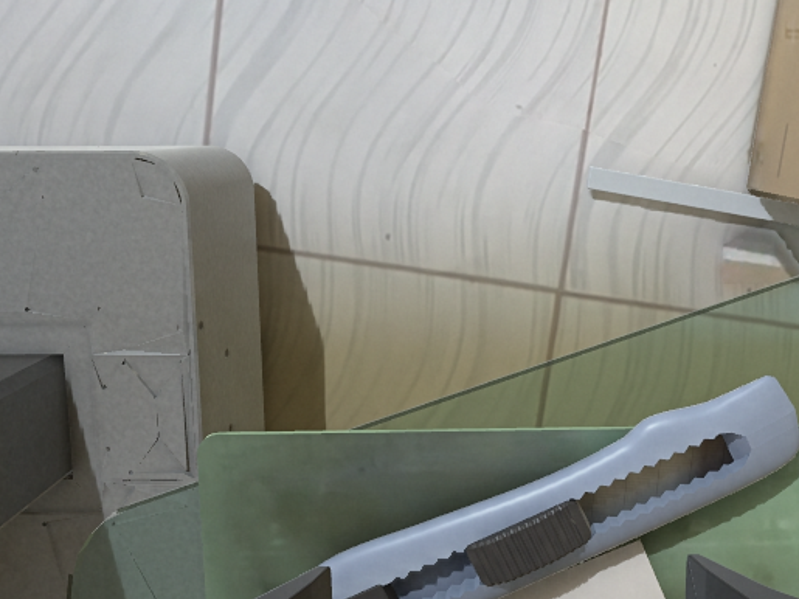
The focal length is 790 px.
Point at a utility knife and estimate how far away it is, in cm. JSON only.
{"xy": [622, 498], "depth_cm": 21.9}
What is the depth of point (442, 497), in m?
0.225
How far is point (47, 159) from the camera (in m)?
0.709
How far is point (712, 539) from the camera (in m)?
0.227
